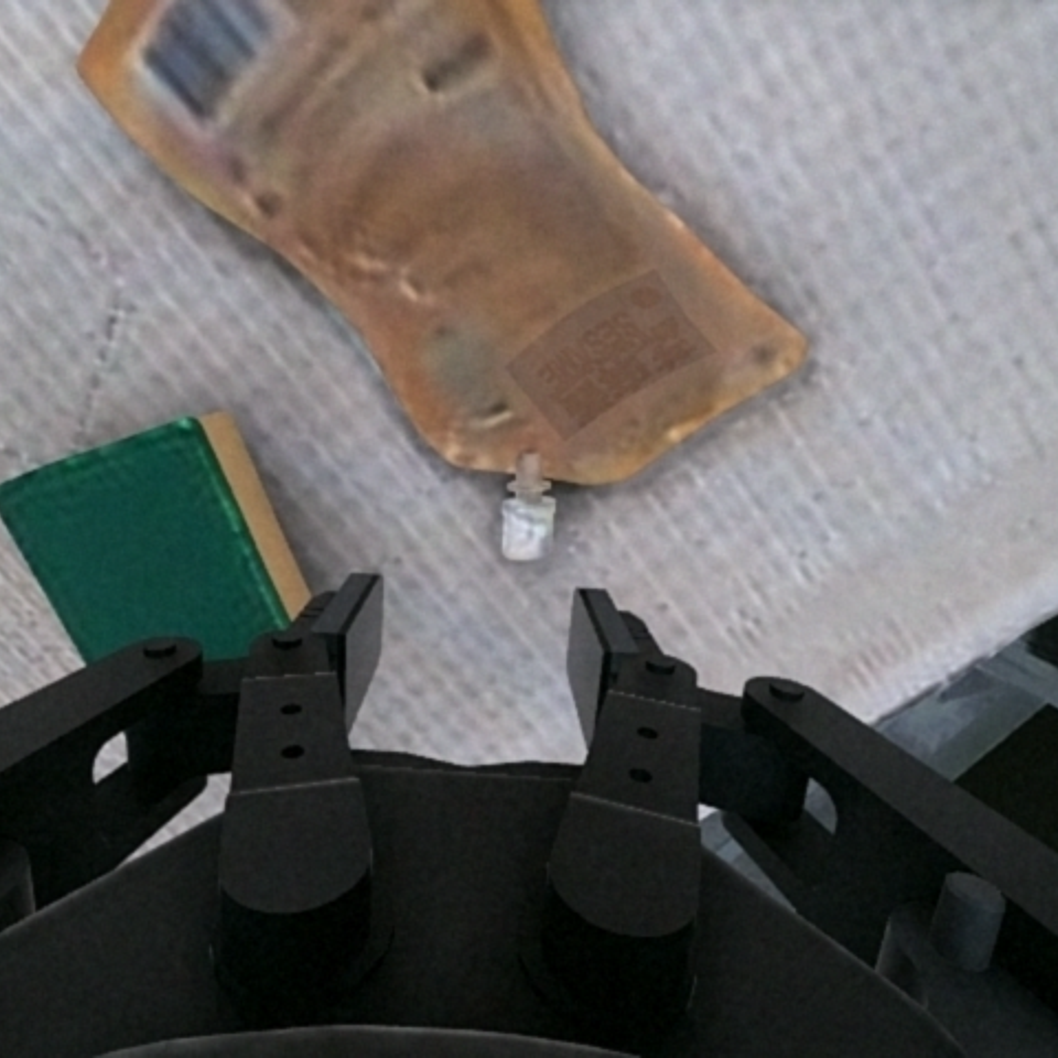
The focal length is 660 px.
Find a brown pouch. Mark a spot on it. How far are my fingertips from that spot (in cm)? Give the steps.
Where the fingertips would meet: pixel (475, 629), depth ≈ 14.9 cm
Brown pouch: pixel (519, 300), depth ≈ 18.8 cm
Ahead = object depth - fingertip depth = 18.8 - 14.9 = 3.9 cm
Right of the fingertips ≈ 1.2 cm
Down from the fingertips ≈ -8.8 cm
Distance = sqrt(ahead^2 + right^2 + down^2) = sqrt(3.9^2 + 1.2^2 + (-8.8)^2) = 9.7 cm
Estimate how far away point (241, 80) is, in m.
0.165
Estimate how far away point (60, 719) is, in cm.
8.3
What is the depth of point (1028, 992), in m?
0.062
